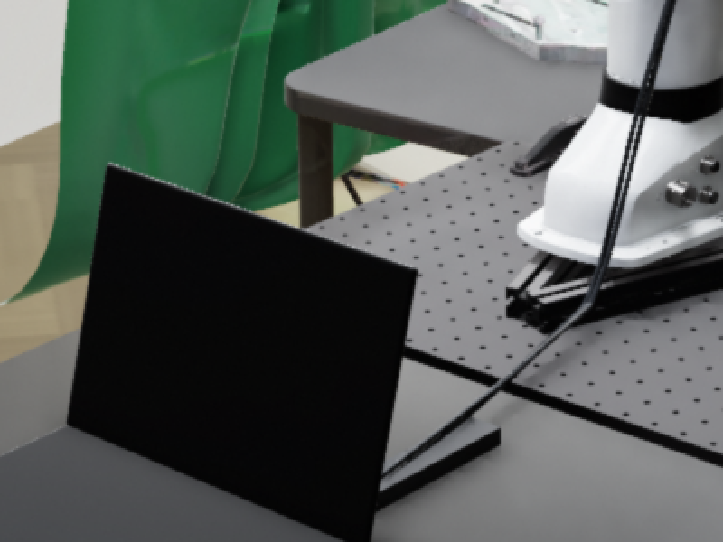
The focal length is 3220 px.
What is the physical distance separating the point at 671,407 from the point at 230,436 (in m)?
0.391

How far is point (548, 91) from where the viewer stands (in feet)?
11.533

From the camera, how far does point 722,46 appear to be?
2.924 metres

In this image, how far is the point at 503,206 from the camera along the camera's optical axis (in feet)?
10.366

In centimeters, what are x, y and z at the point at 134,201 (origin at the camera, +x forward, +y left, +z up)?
(265.7, 18.7, 5.7)

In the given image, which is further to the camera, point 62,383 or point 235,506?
point 62,383

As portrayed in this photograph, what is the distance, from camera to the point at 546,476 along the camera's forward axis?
2.641m

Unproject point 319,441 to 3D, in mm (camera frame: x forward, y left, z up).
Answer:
(2540, 34, -135)

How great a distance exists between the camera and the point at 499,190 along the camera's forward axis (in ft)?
10.498

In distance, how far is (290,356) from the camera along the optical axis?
2555mm

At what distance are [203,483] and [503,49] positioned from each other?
1.143m

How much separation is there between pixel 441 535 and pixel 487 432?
0.158m

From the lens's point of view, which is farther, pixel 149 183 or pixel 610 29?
pixel 610 29

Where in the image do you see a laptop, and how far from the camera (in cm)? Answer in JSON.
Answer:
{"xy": [196, 335], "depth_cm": 262.0}

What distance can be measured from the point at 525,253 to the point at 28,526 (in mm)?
684

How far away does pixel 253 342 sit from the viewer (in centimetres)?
257.9

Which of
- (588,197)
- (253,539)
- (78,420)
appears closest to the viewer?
(253,539)

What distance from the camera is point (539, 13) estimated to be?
3696 millimetres

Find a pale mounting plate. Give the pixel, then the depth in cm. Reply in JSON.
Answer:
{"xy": [544, 26], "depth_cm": 365.4}
